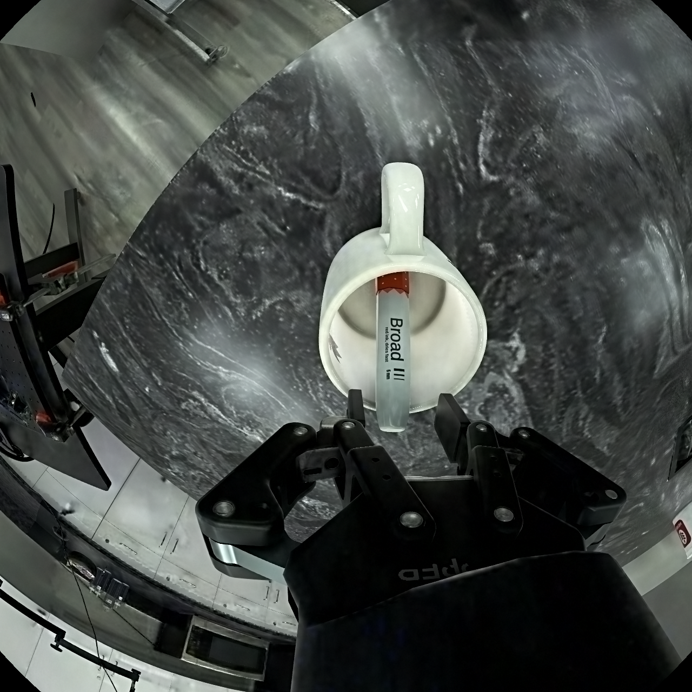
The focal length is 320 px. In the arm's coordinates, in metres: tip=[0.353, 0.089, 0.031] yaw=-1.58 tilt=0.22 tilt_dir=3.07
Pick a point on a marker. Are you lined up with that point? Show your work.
Marker: at (387, 321)
Where the gripper would land: (396, 389)
Gap right in the image ≈ -0.007 m
Gap up in the image ≈ 0.033 m
Image right, in the arm's axes = (cos(yaw), sin(yaw)) = (cos(-1.58), sin(-1.58)) = (-0.009, -1.000)
Image up, in the arm's axes = (-sin(yaw), cos(yaw)) = (1.000, -0.009)
Move = gap right × image right + gap up × image up = -0.007 × (-0.009, -1.000) + 0.033 × (1.000, -0.009) = (0.033, 0.007) m
Target = tip + move = (0.353, 0.089) + (0.033, 0.007) = (0.386, 0.096) m
Distance to move = √(0.033² + 0.007²) = 0.034 m
Lined up (within 0.02 m)? 0.034 ≥ 0.02, so no
